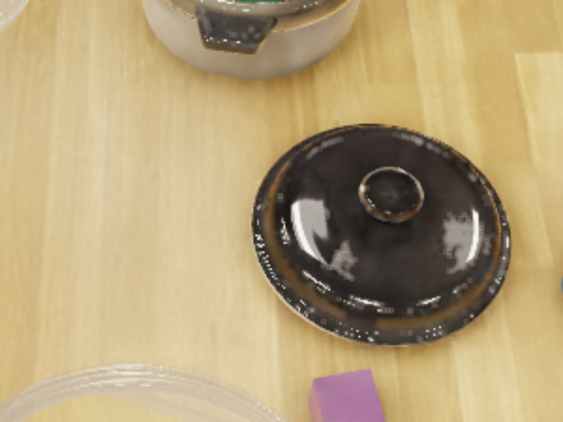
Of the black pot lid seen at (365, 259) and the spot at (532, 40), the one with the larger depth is the spot at (532, 40).
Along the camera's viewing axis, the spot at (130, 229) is 54 centimetres out.
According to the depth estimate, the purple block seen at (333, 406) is 47 centimetres from the camera.
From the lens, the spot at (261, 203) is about 54 centimetres away.
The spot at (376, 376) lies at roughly 51 centimetres from the camera.
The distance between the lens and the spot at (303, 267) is 51 centimetres.
